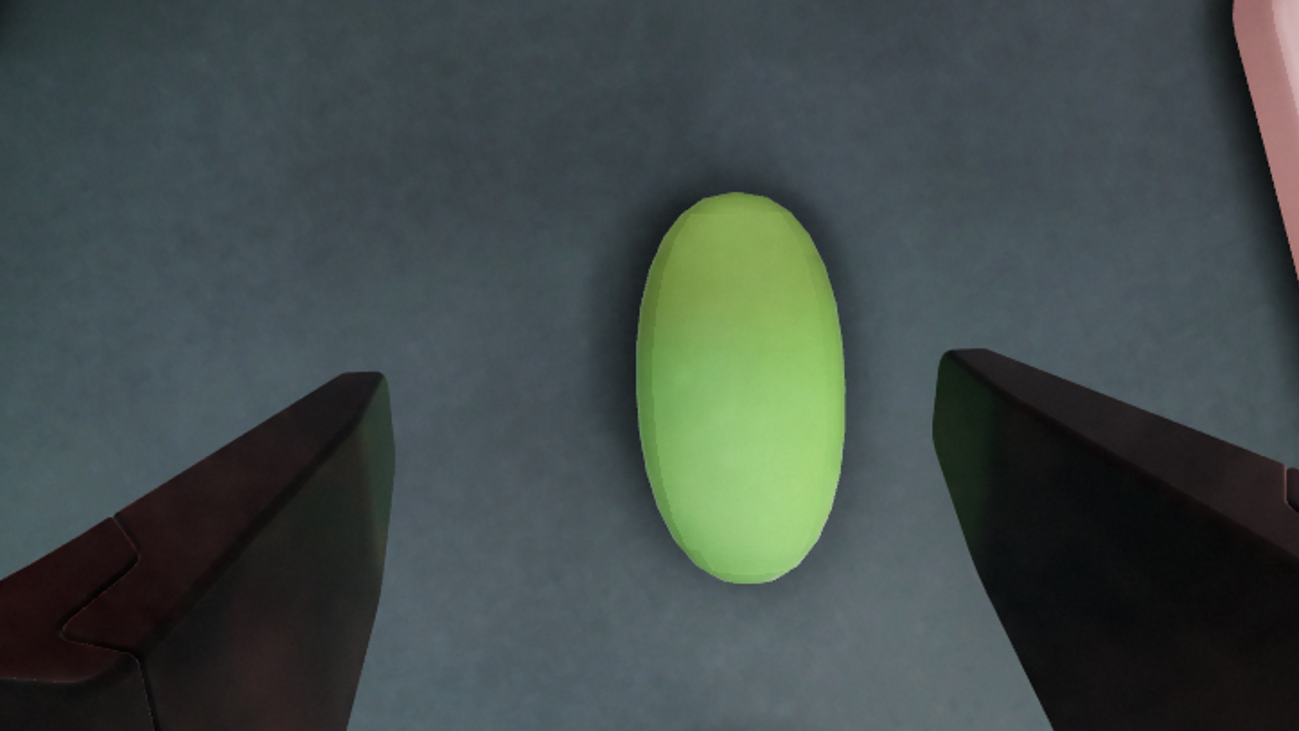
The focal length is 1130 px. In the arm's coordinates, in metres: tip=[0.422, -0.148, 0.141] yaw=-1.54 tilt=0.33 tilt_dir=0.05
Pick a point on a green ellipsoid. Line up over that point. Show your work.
Green ellipsoid: at (746, 475)
Going straight down, the gripper lands at: (626, 324)
Offset right in the picture ≈ 0.016 m
Offset up in the picture ≈ -0.022 m
Picture right, in the arm's axes = (cos(yaw), sin(yaw)) = (cos(-1.54), sin(-1.54)) = (0.031, -1.000)
Picture up, in the arm's axes = (-sin(yaw), cos(yaw)) = (1.000, 0.031)
Move = offset right × picture right + offset up × picture up = 0.016 × (0.031, -1.000) + (-0.022) × (1.000, 0.031) = (-0.022, -0.017) m
Goal = tip + move = (0.422, -0.148) + (-0.022, -0.017) = (0.400, -0.165) m
Distance to move = √((-0.022)² + (-0.017)²) = 0.028 m
Lined up before moving (within 0.02 m)? 0.028 ≥ 0.02, so no
